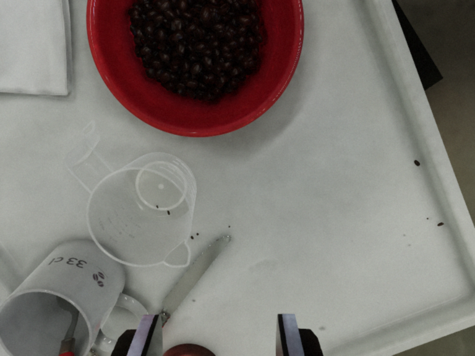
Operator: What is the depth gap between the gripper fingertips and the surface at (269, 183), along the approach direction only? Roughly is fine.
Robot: 0.24 m
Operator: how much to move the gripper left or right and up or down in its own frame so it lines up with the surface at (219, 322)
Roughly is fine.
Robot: left by 0.01 m, down by 0.16 m
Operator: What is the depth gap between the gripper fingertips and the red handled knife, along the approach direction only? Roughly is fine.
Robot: 0.24 m
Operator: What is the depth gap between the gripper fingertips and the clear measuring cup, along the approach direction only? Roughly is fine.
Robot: 0.23 m
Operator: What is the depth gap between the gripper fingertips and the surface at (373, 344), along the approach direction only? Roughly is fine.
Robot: 0.23 m
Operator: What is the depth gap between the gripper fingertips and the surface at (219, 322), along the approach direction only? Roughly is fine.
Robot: 0.24 m
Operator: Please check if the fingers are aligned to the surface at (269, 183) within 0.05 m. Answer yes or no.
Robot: yes
